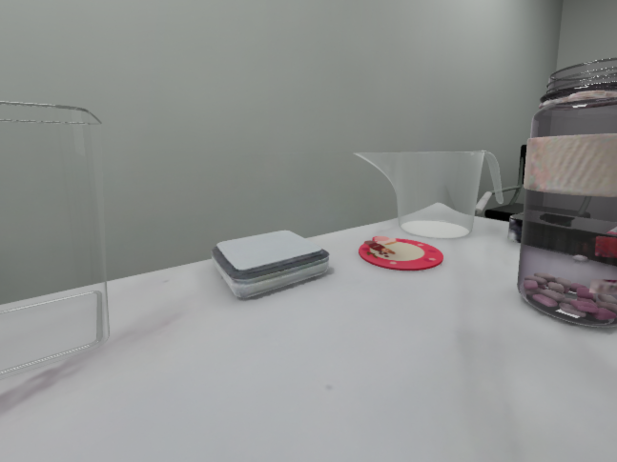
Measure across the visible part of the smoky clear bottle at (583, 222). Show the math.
Physical span ≈ 19.9 cm
Opposite edges: (569, 321), (609, 58)
Span in pixels = √((609 − 569)² + (321 − 58)²) = 266 px
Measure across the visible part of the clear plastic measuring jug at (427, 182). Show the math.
Physical span ≈ 13.8 cm
Opposite edges: (427, 151), (429, 237)
Span in pixels = √((429 − 427)² + (237 − 151)²) = 86 px
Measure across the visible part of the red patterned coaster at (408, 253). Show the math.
Physical span ≈ 11.2 cm
Opposite edges: (358, 249), (443, 260)
Span in pixels = √((443 − 358)² + (260 − 249)²) = 86 px
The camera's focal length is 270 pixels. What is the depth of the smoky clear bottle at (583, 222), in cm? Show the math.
Depth = focal length × physical span ÷ span in pixels = 270 × 19.9 ÷ 266 = 20.2 cm
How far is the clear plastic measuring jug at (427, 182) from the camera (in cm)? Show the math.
Depth = focal length × physical span ÷ span in pixels = 270 × 13.8 ÷ 86 = 43.3 cm
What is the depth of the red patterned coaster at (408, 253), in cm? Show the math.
Depth = focal length × physical span ÷ span in pixels = 270 × 11.2 ÷ 86 = 35.2 cm
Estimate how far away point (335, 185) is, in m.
1.352
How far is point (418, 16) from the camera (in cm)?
154.3
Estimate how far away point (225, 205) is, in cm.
106.8
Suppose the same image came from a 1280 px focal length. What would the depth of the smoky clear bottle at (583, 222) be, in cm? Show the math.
Depth = focal length × physical span ÷ span in pixels = 1280 × 19.9 ÷ 266 = 95.8 cm
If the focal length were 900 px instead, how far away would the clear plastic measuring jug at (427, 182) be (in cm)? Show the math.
Depth = focal length × physical span ÷ span in pixels = 900 × 13.8 ÷ 86 = 144.4 cm
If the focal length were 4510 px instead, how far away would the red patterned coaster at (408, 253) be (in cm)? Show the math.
Depth = focal length × physical span ÷ span in pixels = 4510 × 11.2 ÷ 86 = 587.3 cm
